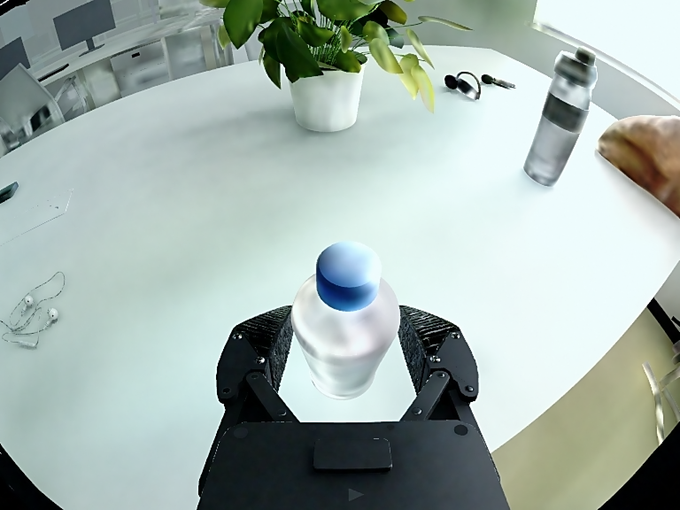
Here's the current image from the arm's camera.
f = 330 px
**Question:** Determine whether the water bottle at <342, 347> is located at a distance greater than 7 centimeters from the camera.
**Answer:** yes

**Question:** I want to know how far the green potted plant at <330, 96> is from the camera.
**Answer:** about 52.5 centimeters

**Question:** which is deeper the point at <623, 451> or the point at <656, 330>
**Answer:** the point at <656, 330>

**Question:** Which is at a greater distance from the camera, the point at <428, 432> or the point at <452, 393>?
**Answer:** the point at <452, 393>

